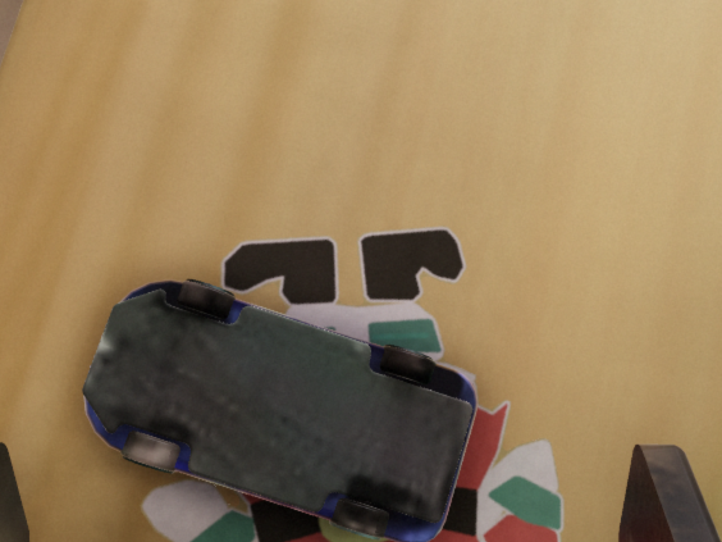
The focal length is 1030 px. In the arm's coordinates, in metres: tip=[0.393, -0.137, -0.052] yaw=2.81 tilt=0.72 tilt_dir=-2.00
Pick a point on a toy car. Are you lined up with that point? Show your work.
Toy car: pixel (321, 443)
Going straight down, the gripper lands at: (319, 429)
Offset right in the picture ≈ 0.001 m
Offset up in the picture ≈ -0.002 m
Picture right, in the arm's axes = (cos(yaw), sin(yaw)) = (cos(2.81), sin(2.81)) = (-0.946, 0.326)
Picture up, in the arm's axes = (-sin(yaw), cos(yaw)) = (-0.326, -0.946)
Move = offset right · picture right + offset up · picture up = 0.001 · (-0.946, 0.326) + (-0.002) · (-0.326, -0.946) = (0.000, 0.002) m
Target = tip + move = (0.393, -0.137) + (0.000, 0.002) = (0.393, -0.135) m
Length of the move = √(0.000² + 0.002²) = 0.002 m
Lined up (within 0.02 m)? 0.002 < 0.02, so yes
